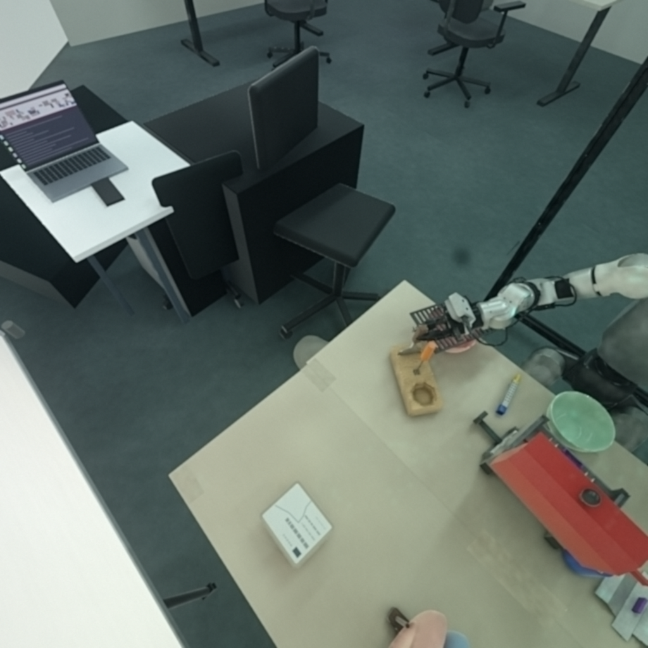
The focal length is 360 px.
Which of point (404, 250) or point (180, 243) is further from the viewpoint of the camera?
point (404, 250)

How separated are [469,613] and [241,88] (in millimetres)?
2133

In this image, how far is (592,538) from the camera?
0.50 m

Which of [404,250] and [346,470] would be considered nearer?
[346,470]

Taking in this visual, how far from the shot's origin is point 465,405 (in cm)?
83.5

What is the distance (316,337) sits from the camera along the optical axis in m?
1.78

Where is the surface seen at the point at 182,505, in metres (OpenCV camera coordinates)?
(-0.548, 0.705, 1.390)

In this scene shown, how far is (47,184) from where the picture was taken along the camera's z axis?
133.5 cm

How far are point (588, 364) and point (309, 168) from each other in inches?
48.75

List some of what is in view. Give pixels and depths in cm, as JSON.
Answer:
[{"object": "green bowl", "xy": [595, 426], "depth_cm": 79.5}, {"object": "barbecue", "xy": [586, 526], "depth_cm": 50.1}]

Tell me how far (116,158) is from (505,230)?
218.1 centimetres

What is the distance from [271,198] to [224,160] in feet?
0.77

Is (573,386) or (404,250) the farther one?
(404,250)

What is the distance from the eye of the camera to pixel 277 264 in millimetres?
1812

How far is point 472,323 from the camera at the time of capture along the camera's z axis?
752 mm

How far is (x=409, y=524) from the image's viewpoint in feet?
2.29

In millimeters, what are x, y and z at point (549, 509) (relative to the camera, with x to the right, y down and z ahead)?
(341, 280, 542)

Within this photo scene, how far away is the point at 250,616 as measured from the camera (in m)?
1.22
